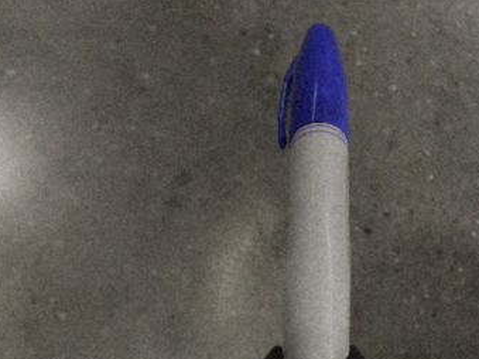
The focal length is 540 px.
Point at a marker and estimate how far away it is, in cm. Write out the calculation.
Position in the image: (325, 273)
Endpoints: (284, 290), (350, 290)
Size in the image = 350 - 284 = 66 px
Real size ≈ 1.5 cm
Depth = focal length × real size / size in the image = 540 × 1.5 / 66 = 12.3 cm
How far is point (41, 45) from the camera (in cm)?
20.8
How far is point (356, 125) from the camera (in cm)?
25.4
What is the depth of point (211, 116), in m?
0.230
